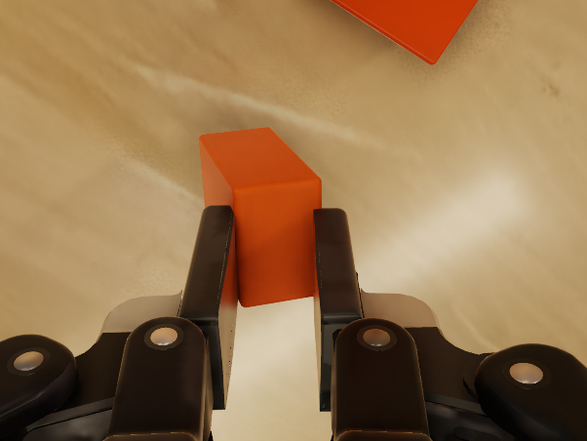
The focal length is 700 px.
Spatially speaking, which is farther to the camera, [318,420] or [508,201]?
[318,420]

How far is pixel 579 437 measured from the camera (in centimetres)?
8.9

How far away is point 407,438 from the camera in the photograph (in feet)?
0.272

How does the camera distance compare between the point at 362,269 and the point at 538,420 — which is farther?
the point at 362,269

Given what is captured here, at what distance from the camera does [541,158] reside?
0.690 feet

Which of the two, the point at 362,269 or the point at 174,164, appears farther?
the point at 362,269

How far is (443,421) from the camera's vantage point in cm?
10.0

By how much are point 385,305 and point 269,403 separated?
124mm

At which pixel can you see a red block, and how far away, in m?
[282, 211], 0.140 m

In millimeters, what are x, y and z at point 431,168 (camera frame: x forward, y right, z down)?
(205, 40, -15)

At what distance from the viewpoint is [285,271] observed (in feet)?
0.478

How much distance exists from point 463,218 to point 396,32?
7.6 centimetres

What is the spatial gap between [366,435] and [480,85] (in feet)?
0.449

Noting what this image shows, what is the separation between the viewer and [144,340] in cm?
10.3

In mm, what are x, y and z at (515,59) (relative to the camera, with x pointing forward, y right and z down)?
(195, 62, -45)

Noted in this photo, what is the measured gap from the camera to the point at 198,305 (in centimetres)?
11.3

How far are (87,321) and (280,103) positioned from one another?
85 millimetres

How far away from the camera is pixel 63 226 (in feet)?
0.628
